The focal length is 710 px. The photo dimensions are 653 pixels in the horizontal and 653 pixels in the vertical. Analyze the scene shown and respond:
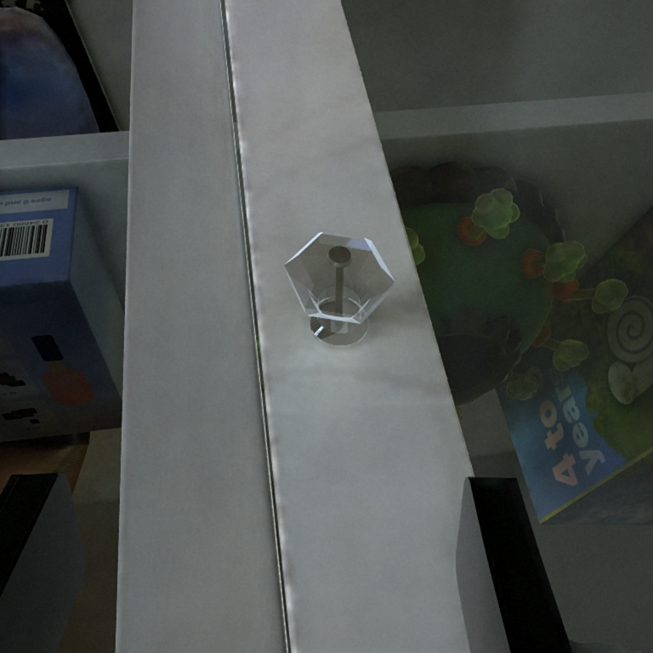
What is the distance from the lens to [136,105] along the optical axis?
0.32m

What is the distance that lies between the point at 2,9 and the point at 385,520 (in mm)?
530

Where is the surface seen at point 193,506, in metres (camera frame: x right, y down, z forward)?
(-0.039, 0.053, 0.211)

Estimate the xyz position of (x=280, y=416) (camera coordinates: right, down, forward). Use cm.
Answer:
(-1.4, 2.8, 21.9)

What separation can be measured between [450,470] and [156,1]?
0.29 m

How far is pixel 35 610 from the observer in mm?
96

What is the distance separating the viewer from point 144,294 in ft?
0.84

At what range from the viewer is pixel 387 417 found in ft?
0.72

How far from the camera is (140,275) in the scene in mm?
262

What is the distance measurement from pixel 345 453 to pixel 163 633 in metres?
0.07

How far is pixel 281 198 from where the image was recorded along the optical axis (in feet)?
0.90

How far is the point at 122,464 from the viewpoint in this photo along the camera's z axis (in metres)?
0.22

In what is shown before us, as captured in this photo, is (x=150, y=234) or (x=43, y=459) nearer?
(x=150, y=234)

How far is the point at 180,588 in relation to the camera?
0.20 m

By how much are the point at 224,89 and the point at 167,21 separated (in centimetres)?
6.4

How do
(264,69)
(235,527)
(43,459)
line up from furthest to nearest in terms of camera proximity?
(43,459) > (264,69) > (235,527)

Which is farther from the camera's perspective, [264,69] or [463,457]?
[264,69]

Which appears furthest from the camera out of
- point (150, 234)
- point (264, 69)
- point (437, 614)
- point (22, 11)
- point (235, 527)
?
point (22, 11)

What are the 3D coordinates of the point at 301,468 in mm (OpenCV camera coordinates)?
(-7, 42, 209)

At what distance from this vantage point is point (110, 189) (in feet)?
1.17

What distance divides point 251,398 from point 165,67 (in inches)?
7.31

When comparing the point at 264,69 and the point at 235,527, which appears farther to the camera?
the point at 264,69

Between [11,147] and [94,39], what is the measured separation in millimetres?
294
